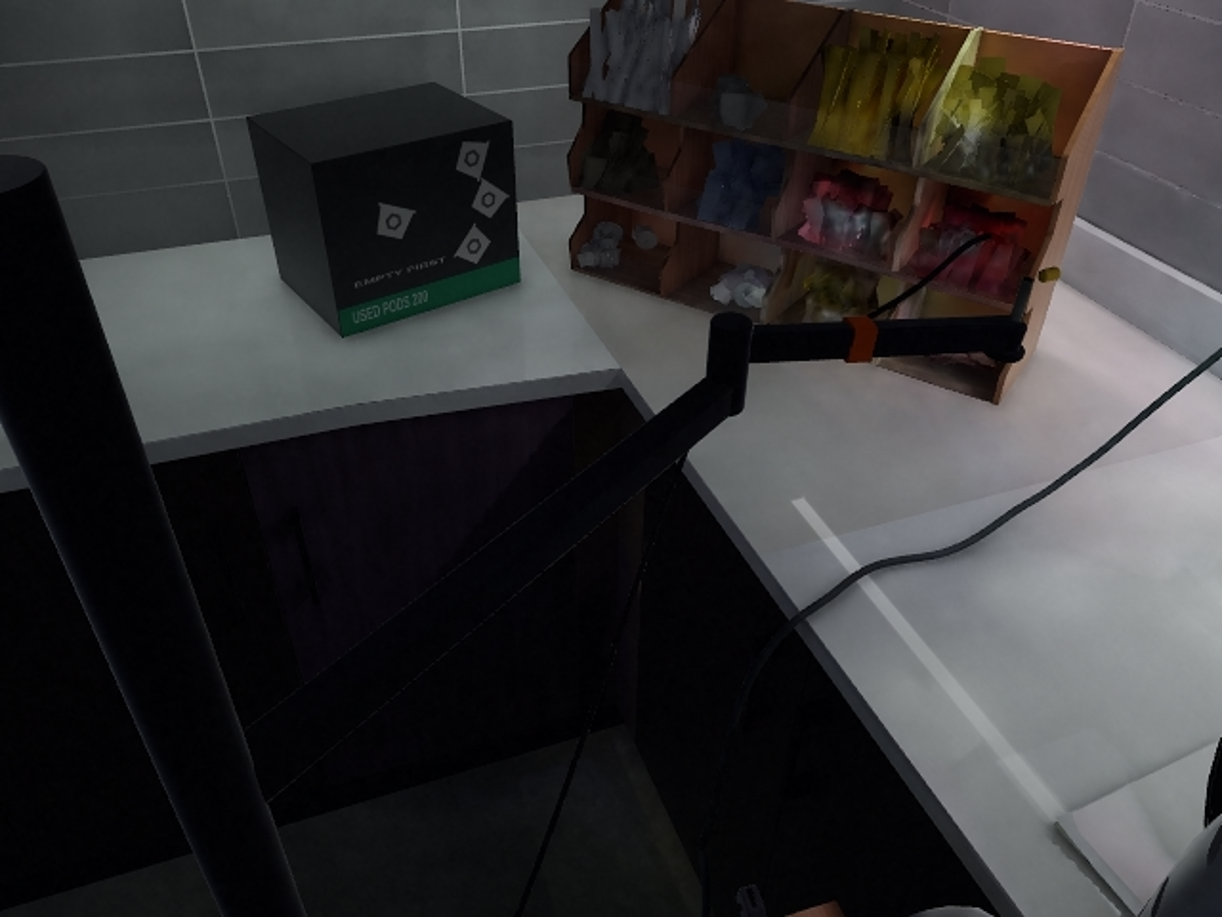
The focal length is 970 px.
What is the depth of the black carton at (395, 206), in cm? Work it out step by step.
Actual span ≈ 37.0 cm
Edges: (271, 231), (515, 183)
Apparent span = √((515 − 271)² + (231 − 183)²) = 249 px
Distance = focal length × actual span / apparent span = 970 × 37.0 / 249 = 144.1 cm
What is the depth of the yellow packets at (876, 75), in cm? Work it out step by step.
Actual span ≈ 13.6 cm
Edges: (823, 69), (937, 82)
Apparent span = √((937 − 823)² + (82 − 69)²) = 115 px
Distance = focal length × actual span / apparent span = 970 × 13.6 / 115 = 114.7 cm
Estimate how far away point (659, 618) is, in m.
1.438
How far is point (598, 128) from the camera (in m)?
1.467
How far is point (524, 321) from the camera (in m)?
1.416
